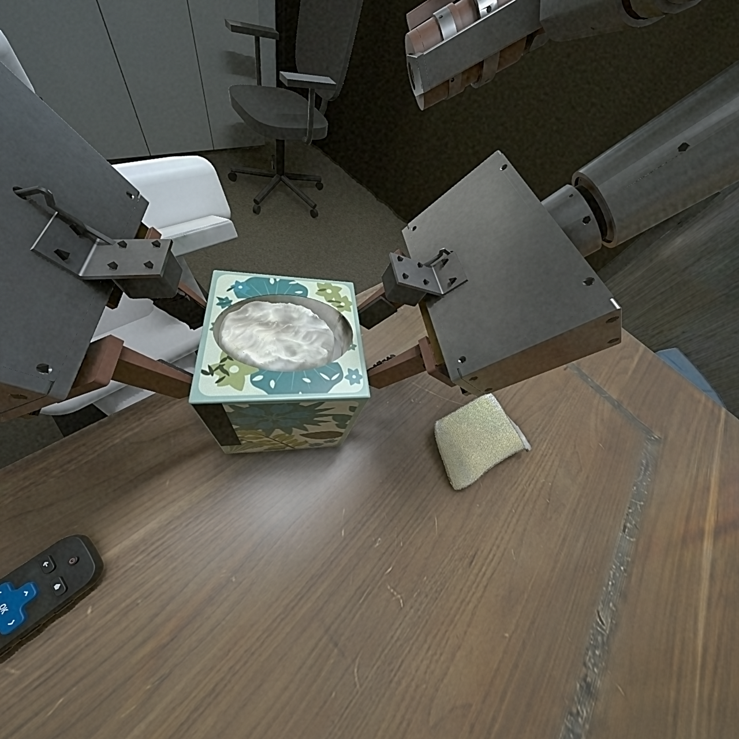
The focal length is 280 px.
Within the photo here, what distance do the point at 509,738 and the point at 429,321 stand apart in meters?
0.33

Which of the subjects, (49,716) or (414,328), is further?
(414,328)

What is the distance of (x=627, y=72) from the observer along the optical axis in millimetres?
1131

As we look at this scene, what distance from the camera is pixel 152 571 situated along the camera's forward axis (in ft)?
0.71

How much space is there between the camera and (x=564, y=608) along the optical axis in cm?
28.0

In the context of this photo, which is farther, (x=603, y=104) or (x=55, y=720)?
(x=603, y=104)

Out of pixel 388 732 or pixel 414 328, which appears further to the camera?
pixel 414 328

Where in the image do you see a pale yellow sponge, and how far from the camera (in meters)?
(476, 450), 0.318 meters

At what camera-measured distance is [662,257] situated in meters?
1.36

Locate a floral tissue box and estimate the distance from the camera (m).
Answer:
(238, 389), 0.176 m

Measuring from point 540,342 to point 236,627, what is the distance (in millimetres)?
291

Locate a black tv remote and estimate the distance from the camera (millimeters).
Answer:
(64, 582), 190 millimeters

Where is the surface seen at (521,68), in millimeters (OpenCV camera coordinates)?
(719, -1428, 1329)

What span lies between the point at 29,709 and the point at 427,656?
0.27 m

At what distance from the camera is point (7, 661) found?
180 millimetres

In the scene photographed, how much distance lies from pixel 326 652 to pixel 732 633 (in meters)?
0.45

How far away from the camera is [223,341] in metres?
0.19

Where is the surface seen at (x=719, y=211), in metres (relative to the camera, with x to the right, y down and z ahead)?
(1.473, -0.664, 1.179)

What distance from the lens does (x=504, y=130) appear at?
148.4cm

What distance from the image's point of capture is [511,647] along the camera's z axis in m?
0.25
